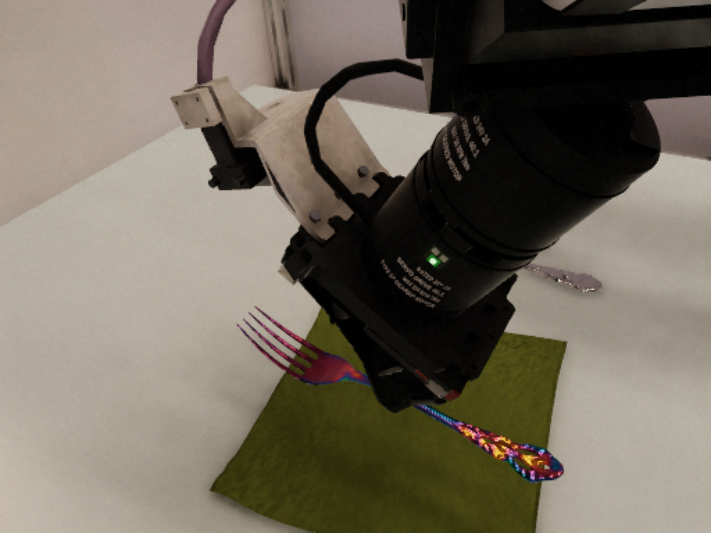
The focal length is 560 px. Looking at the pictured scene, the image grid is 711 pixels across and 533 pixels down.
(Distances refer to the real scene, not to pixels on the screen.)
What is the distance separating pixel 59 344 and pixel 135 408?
0.11m

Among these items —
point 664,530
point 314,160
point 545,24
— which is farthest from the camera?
point 664,530

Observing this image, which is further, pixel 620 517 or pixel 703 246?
pixel 703 246

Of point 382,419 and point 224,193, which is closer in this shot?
point 382,419

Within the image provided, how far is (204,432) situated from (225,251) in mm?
215

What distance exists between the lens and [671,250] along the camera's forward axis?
516 mm

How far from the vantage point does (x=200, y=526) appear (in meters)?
0.34

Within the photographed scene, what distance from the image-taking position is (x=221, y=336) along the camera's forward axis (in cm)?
47.0

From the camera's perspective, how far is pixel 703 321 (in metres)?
0.45

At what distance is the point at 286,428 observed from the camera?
0.39 m

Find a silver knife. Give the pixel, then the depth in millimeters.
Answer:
(586, 283), 481 millimeters

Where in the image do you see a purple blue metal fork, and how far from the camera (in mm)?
[500, 450], 297 mm

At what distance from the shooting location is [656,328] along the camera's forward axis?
17.42 inches

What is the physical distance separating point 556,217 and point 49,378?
0.42 metres

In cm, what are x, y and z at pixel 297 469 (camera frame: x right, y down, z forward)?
(-3.7, 13.2, 36.5)

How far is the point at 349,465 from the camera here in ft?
1.20

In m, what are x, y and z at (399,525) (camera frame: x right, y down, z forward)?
(0.026, 0.154, 0.332)

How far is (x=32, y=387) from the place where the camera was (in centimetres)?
44.0

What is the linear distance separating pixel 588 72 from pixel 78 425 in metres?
0.41
